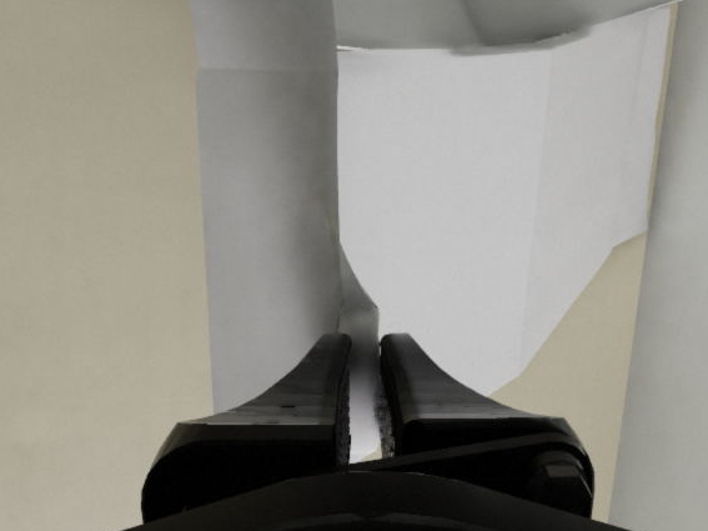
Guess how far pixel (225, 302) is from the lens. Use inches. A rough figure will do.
8

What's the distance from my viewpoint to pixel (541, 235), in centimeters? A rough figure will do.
36

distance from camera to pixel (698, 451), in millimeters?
507

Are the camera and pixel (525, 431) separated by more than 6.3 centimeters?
Yep.

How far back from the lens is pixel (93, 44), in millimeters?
350

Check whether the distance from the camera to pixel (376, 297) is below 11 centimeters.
Nope.

